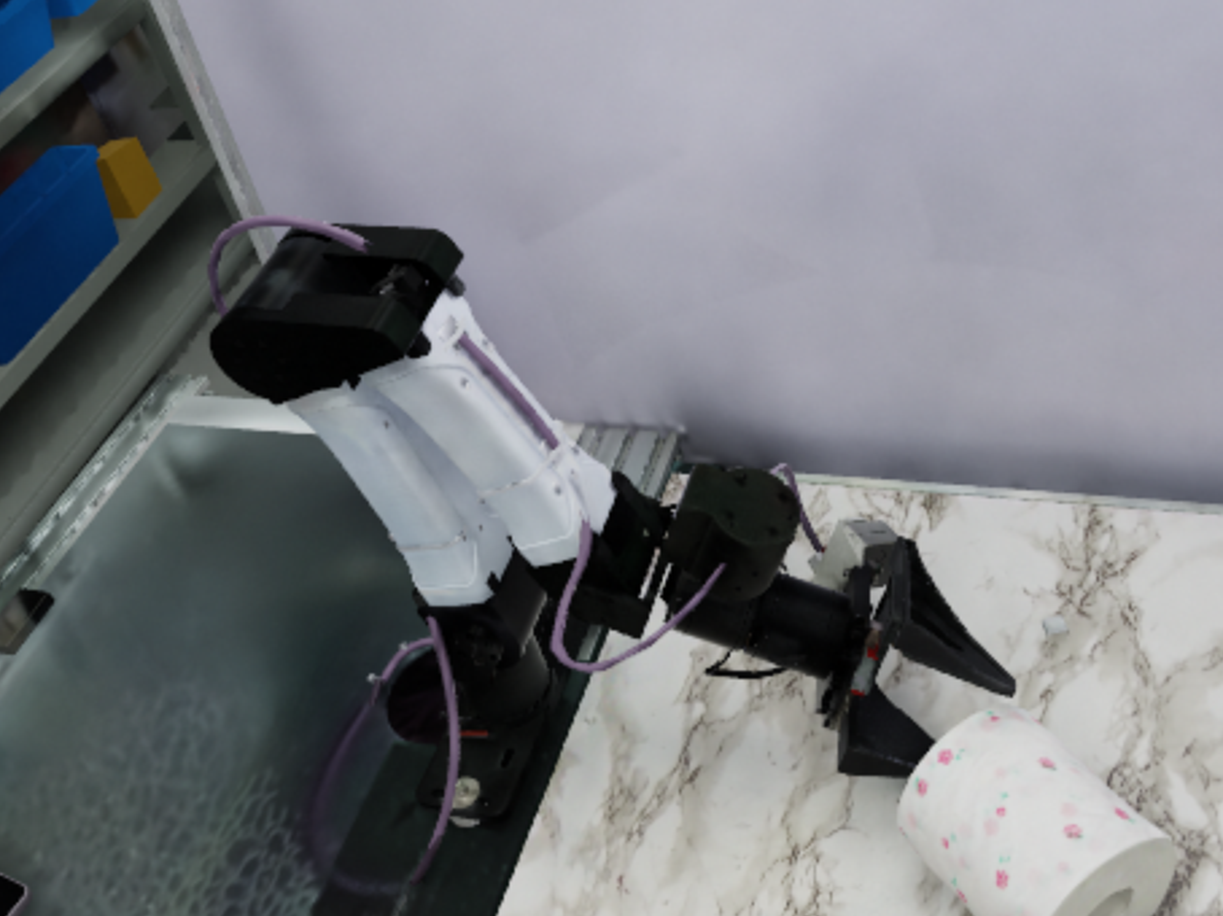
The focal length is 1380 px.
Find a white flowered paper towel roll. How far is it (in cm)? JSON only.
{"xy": [987, 823], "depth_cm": 77.7}
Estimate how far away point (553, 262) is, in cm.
115.3
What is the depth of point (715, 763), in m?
0.954
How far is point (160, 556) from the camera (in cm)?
123.7
